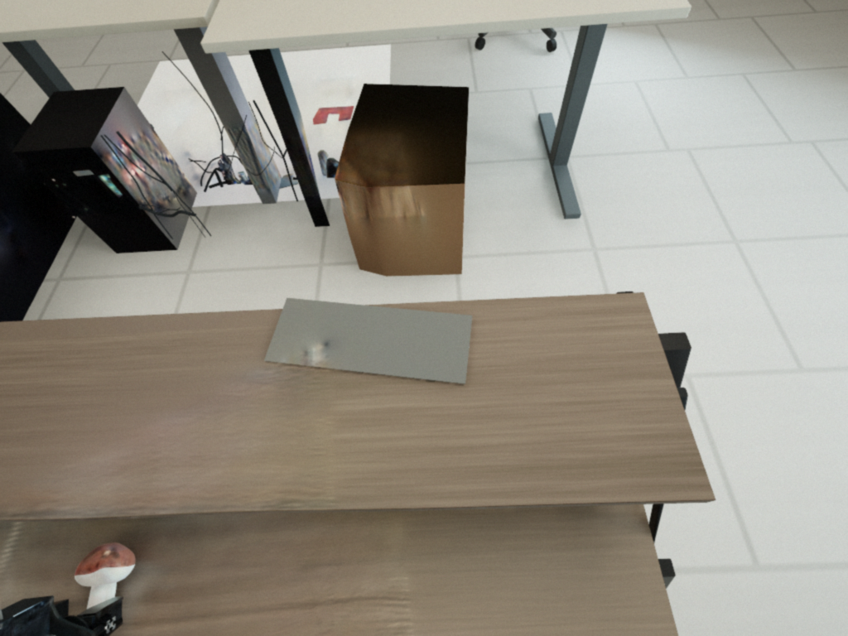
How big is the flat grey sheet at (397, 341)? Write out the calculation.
True size ≈ 19.9 cm
Edge pixels: (275, 328), (468, 349)
Size in pixels = √((468 - 275)² + (349 - 328)²) = 194 px
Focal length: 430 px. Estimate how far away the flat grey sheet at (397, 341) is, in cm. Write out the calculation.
Depth = focal length · true size / size in pixels = 430 · 19.9 / 194 = 44.1 cm
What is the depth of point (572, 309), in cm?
43.6
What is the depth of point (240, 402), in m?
0.405
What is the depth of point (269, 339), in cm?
43.8
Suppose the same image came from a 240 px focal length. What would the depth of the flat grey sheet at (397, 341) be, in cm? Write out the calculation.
Depth = focal length · true size / size in pixels = 240 · 19.9 / 194 = 24.6 cm
